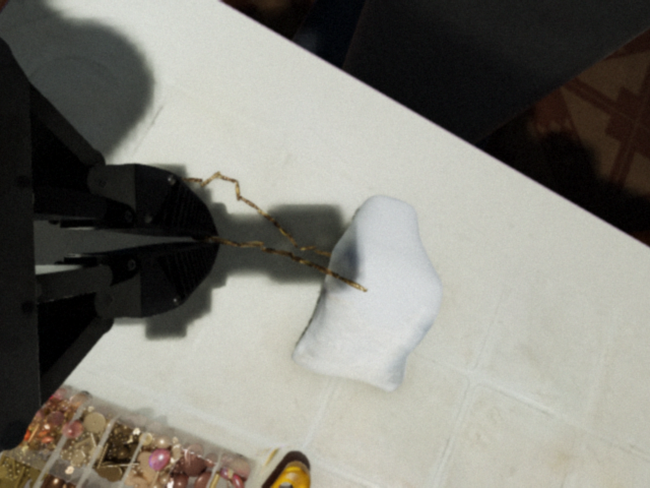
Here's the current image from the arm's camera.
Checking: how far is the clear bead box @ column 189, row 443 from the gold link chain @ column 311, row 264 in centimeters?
Roughly 13.3 cm
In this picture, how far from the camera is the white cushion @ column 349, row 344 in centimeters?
Roughly 19.3 cm
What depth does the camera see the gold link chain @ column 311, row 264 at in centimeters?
Roughly 17.9 cm
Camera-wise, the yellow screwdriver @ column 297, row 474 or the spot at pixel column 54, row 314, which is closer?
The spot at pixel column 54, row 314
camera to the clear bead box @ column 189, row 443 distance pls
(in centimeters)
Roughly 21.0 cm
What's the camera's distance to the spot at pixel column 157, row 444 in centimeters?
Roughly 20.8 cm
